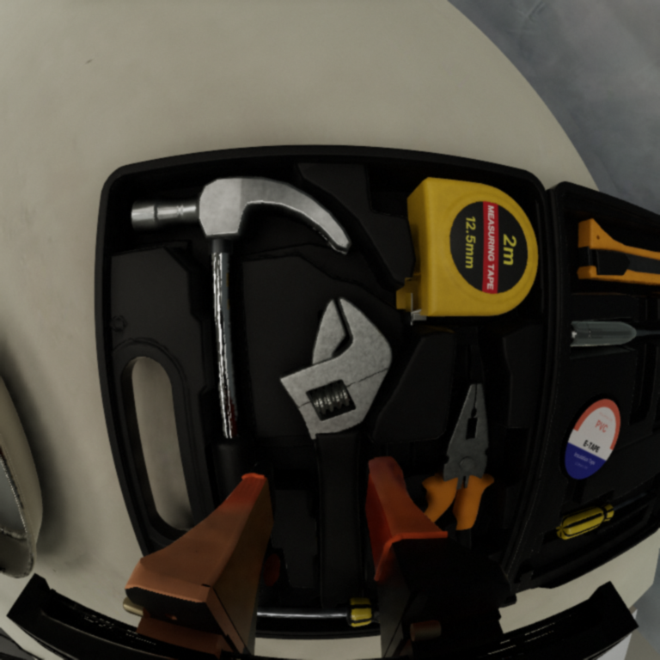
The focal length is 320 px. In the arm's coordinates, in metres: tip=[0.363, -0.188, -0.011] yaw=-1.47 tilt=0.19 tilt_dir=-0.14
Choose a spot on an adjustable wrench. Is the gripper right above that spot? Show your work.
Adjustable wrench: pixel (336, 418)
Where the gripper would land: (319, 464)
Error right in the image ≈ 0.007 m
Error up in the image ≈ 0.021 m
Image right, in the arm's axes = (cos(yaw), sin(yaw)) = (cos(-1.47), sin(-1.47)) = (0.101, -0.995)
Image up, in the arm's axes = (-sin(yaw), cos(yaw)) = (0.995, 0.101)
Move = error right · image right + error up · image up = 0.007 · (0.101, -0.995) + 0.021 · (0.995, 0.101) = (0.022, -0.005) m
New position = tip + move = (0.363, -0.188) + (0.022, -0.005) = (0.385, -0.193) m
Distance to move = √(0.022² + (-0.005)²) = 0.023 m
Lined up (within 0.02 m)? 0.023 ≥ 0.02, so no
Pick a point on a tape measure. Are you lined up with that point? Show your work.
Tape measure: pixel (478, 222)
Where the gripper would land: (319, 464)
Error right in the image ≈ 0.063 m
Error up in the image ≈ 0.101 m
Image right, in the arm's axes = (cos(yaw), sin(yaw)) = (cos(-1.47), sin(-1.47)) = (0.101, -0.995)
Image up, in the arm's axes = (-sin(yaw), cos(yaw)) = (0.995, 0.101)
Move = error right · image right + error up · image up = 0.063 · (0.101, -0.995) + 0.101 · (0.995, 0.101) = (0.107, -0.052) m
New position = tip + move = (0.363, -0.188) + (0.107, -0.052) = (0.470, -0.240) m
Distance to move = √(0.107² + (-0.052)²) = 0.119 m
Lined up (within 0.02 m)? 0.119 ≥ 0.02, so no
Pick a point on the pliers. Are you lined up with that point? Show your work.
Pliers: pixel (469, 455)
Where the gripper would land: (319, 464)
Error right in the image ≈ 0.072 m
Error up in the image ≈ -0.003 m
Image right, in the arm's axes = (cos(yaw), sin(yaw)) = (cos(-1.47), sin(-1.47)) = (0.101, -0.995)
Image up, in the arm's axes = (-sin(yaw), cos(yaw)) = (0.995, 0.101)
Move = error right · image right + error up · image up = 0.072 · (0.101, -0.995) + (-0.003) · (0.995, 0.101) = (0.004, -0.072) m
New position = tip + move = (0.363, -0.188) + (0.004, -0.072) = (0.367, -0.260) m
Distance to move = √(0.004² + (-0.072)²) = 0.072 m
Lined up (within 0.02 m)? 0.072 ≥ 0.02, so no
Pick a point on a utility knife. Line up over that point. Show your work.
Utility knife: pixel (598, 265)
Where the gripper would land: (319, 464)
Error right in the image ≈ 0.144 m
Error up in the image ≈ 0.092 m
Image right, in the arm's axes = (cos(yaw), sin(yaw)) = (cos(-1.47), sin(-1.47)) = (0.101, -0.995)
Image up, in the arm's axes = (-sin(yaw), cos(yaw)) = (0.995, 0.101)
Move = error right · image right + error up · image up = 0.144 · (0.101, -0.995) + 0.092 · (0.995, 0.101) = (0.106, -0.134) m
New position = tip + move = (0.363, -0.188) + (0.106, -0.134) = (0.469, -0.322) m
Distance to move = √(0.106² + (-0.134)²) = 0.171 m
Lined up already (within 0.02 m)? 0.171 ≥ 0.02, so no
